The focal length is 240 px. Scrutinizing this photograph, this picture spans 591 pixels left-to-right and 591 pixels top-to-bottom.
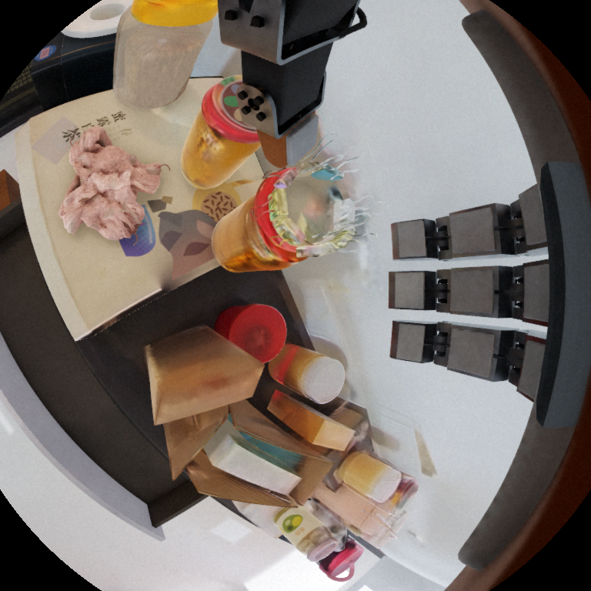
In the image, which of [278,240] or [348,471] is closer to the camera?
[278,240]

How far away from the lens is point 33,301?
0.250 metres

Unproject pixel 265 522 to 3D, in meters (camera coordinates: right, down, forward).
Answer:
(-0.057, 0.433, 0.320)

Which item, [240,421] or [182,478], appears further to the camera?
[182,478]

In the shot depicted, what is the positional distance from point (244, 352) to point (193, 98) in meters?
0.348

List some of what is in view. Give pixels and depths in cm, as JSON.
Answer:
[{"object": "tall narrow cardboard box", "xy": [190, 372], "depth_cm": 21.1}, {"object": "green label jar", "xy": [301, 531], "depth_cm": 28.1}, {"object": "pink cloth", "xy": [107, 186], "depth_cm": 17.5}, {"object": "orange box", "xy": [338, 440], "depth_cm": 33.0}]

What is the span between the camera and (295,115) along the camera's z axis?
3.49 inches

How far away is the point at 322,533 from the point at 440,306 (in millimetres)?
420

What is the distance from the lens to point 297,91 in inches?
2.80

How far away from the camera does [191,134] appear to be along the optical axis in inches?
7.00

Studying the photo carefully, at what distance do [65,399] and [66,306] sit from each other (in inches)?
11.02

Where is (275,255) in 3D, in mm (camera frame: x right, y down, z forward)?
(-16, -31, 187)

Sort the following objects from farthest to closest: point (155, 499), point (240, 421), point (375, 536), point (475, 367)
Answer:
point (155, 499)
point (375, 536)
point (240, 421)
point (475, 367)

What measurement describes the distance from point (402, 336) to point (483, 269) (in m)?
0.075

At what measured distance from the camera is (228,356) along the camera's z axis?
24.0 cm

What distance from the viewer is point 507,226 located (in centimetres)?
10.2

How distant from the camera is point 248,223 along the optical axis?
187mm

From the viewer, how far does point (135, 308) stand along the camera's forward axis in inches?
8.97
